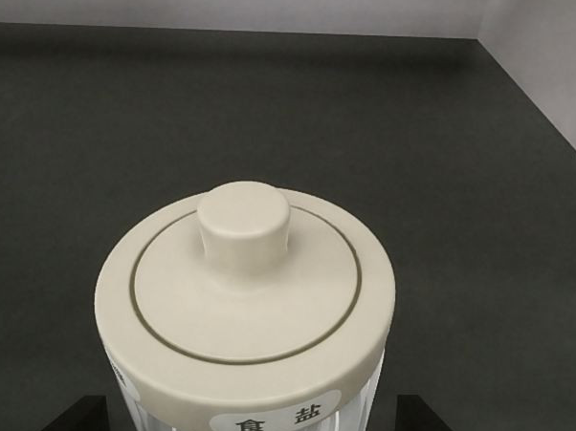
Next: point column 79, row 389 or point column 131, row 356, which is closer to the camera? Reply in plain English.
Comparing point column 79, row 389 and point column 131, row 356, the smaller distance from the camera belongs to point column 131, row 356.
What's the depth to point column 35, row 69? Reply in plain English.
Measured from the camera, point column 35, row 69 is 473mm away.
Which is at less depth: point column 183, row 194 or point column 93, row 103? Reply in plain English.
Between point column 183, row 194 and point column 93, row 103, the lens is nearest to point column 183, row 194.
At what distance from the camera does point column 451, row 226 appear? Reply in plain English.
The camera is separated from point column 451, row 226 by 261mm.
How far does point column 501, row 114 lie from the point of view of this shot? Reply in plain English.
From the lens, point column 501, row 114 is about 392mm away.
